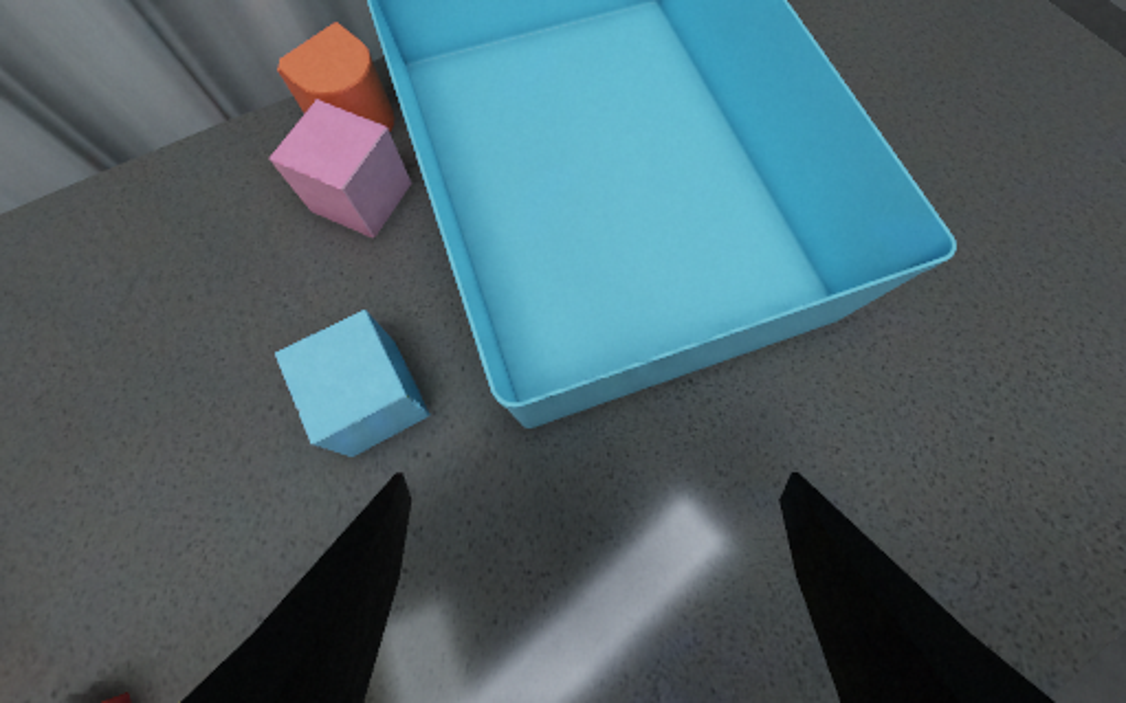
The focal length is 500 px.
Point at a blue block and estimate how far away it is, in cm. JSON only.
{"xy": [352, 365], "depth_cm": 27.5}
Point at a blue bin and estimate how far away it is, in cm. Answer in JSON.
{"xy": [720, 205], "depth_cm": 37.0}
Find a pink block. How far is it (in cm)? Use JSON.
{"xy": [326, 168], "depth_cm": 31.4}
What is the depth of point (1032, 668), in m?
0.28
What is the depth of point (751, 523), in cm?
30.0
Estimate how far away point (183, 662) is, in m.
0.28
